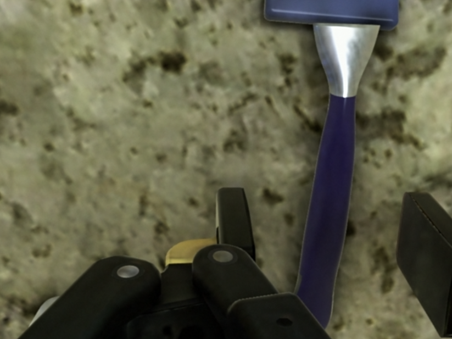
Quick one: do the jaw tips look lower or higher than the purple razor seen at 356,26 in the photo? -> Lower
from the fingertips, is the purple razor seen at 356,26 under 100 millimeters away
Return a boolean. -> True
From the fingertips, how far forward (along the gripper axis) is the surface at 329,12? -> About 24 millimeters
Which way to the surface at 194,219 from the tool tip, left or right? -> Left
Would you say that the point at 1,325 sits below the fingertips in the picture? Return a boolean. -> True
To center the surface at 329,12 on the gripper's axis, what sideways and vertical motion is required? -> 4 millimeters to the right; 53 millimeters up
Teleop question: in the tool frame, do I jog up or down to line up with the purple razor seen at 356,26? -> Up
